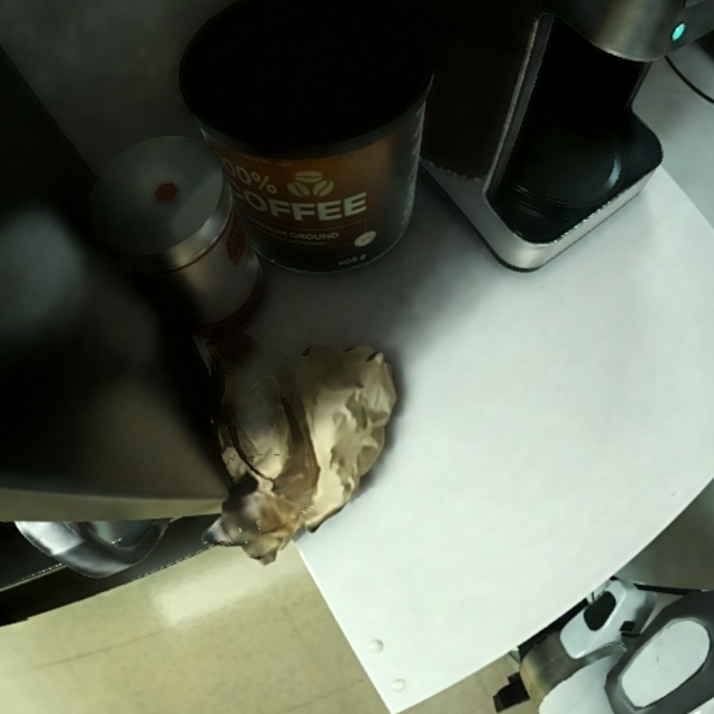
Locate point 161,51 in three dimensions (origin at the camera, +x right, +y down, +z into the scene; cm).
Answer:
(-15.3, -24.6, 33.3)

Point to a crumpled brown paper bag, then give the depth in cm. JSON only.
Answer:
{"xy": [330, 396], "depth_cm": 32.0}

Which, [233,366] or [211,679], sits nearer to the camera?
[233,366]

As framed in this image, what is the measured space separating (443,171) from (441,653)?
14.67 inches

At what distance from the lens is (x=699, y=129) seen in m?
0.614

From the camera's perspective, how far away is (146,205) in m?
0.262

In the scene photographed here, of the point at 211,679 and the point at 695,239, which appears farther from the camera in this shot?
the point at 211,679

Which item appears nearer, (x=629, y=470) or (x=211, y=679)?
(x=629, y=470)

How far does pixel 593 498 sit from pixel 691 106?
66.1 cm

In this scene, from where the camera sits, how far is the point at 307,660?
1.055m

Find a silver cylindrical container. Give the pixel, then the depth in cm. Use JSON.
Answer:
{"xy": [212, 283], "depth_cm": 31.1}

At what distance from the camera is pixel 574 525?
1.150 ft

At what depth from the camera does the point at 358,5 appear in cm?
28.6

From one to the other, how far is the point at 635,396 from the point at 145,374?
364 mm

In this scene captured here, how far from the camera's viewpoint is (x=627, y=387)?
1.242 ft

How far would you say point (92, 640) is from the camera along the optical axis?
1.044m

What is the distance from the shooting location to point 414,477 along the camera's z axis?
36.2 centimetres

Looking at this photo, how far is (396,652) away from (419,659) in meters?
0.018

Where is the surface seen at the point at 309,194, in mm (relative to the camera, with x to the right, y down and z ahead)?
(-28, -99, 297)
